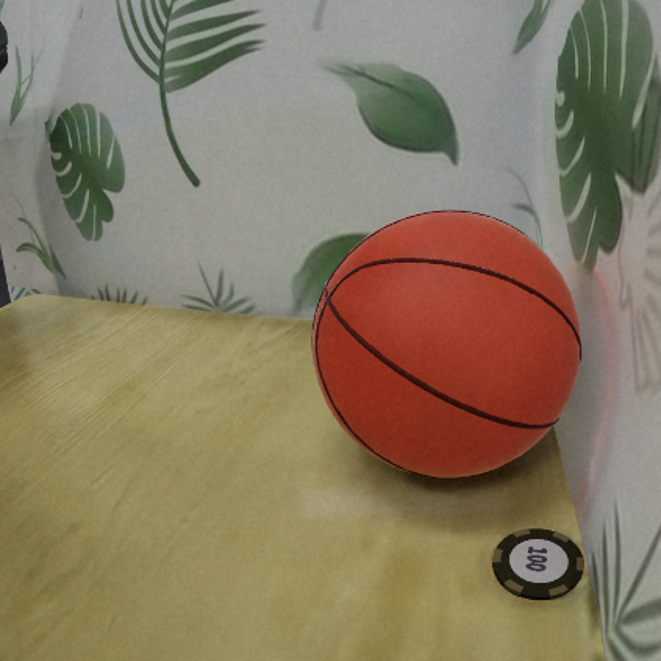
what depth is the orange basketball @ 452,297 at ~17.1cm
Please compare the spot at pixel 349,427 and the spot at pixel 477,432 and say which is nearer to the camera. the spot at pixel 477,432
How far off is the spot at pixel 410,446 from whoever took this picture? ~18.7cm
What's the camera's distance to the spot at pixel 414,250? ~18.5cm
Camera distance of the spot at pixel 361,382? ~18.7cm
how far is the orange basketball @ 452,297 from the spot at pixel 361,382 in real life ~4.8cm
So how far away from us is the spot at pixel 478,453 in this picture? ~18.4cm
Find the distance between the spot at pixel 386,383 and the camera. ~17.9cm
